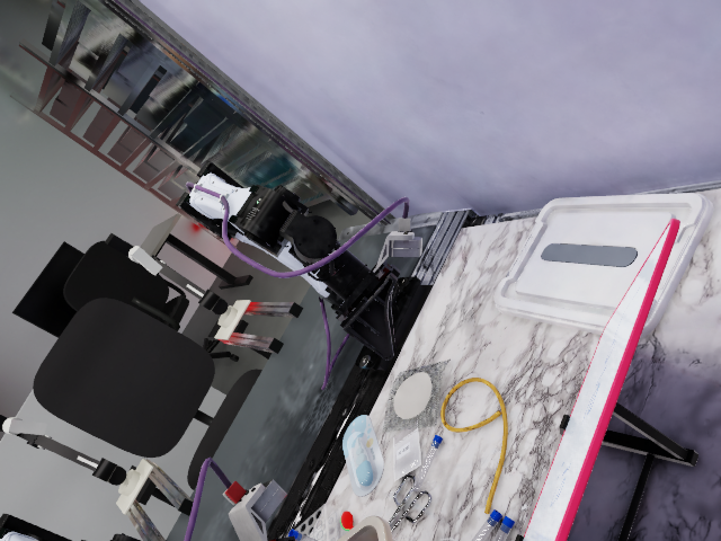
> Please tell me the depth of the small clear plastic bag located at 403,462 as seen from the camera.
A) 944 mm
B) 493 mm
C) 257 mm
A) 944 mm
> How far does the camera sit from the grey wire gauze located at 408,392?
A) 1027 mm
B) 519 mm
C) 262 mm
A) 1027 mm
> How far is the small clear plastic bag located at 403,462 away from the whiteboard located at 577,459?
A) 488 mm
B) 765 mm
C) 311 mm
A) 488 mm
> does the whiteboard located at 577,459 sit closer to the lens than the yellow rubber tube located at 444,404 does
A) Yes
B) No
A) Yes
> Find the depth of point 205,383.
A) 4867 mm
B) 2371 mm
B) 2371 mm
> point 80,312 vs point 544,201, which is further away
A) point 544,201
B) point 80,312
B) point 80,312
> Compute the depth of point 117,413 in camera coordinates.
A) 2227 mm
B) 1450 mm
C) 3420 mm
A) 2227 mm
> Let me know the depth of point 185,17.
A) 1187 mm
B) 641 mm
A) 1187 mm
